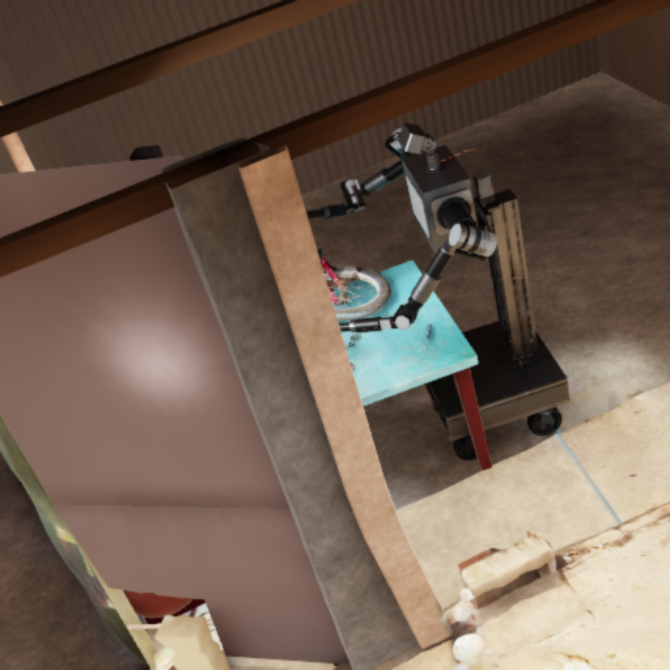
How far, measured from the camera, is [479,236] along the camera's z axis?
11.455 feet

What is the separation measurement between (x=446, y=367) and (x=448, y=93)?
1.606m

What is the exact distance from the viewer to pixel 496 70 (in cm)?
243.9

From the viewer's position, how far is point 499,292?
419.5 cm

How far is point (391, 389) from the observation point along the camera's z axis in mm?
3843

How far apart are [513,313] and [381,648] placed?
152.8 cm

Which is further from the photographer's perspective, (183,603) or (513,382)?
(513,382)

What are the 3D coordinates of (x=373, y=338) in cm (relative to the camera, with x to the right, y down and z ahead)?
(15.7, 1.3, 410.1)

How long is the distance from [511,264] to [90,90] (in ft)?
6.216

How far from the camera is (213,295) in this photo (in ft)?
7.883

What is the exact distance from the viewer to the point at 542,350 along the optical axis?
4.353m

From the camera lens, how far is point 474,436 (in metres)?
4.133

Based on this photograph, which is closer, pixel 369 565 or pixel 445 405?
pixel 369 565

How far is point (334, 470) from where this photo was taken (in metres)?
2.841

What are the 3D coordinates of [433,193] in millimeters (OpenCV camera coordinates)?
(361, -519, 3675)

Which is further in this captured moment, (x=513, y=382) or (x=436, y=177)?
(x=513, y=382)

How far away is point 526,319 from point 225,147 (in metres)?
2.217
